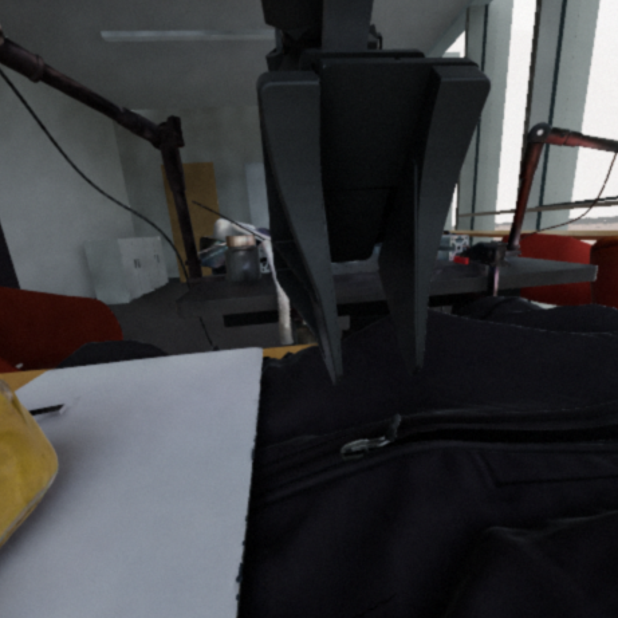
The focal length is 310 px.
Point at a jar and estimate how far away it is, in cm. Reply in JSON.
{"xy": [248, 255], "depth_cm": 49.9}
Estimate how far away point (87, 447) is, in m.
0.177
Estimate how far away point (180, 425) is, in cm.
19.0
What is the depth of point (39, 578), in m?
0.109
